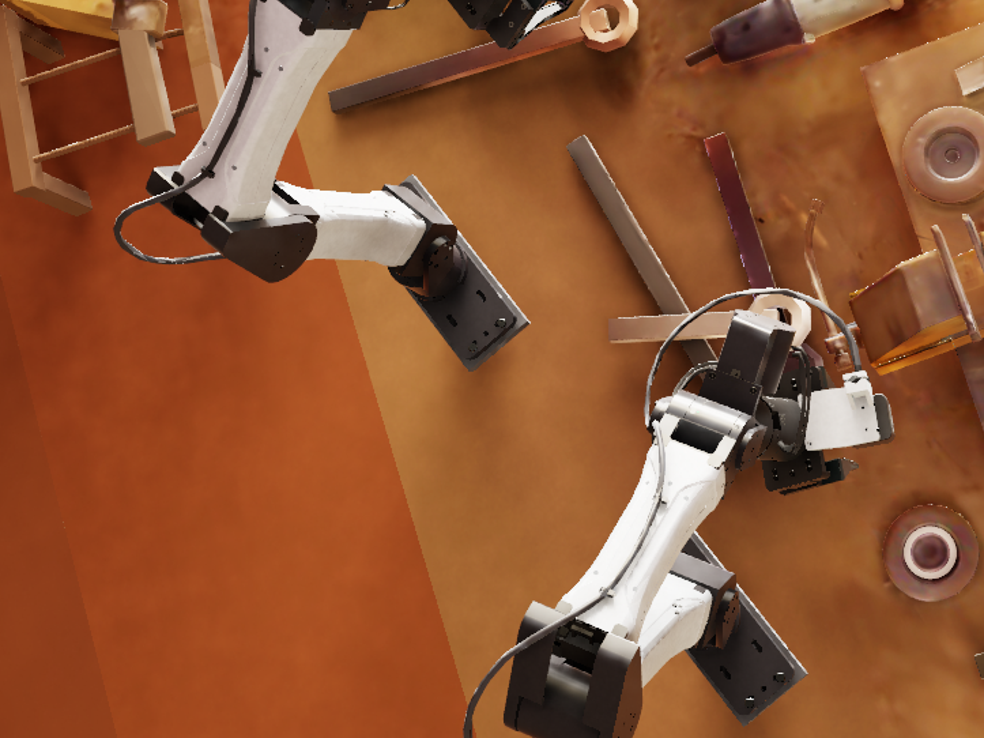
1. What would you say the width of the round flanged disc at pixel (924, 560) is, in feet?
0.3
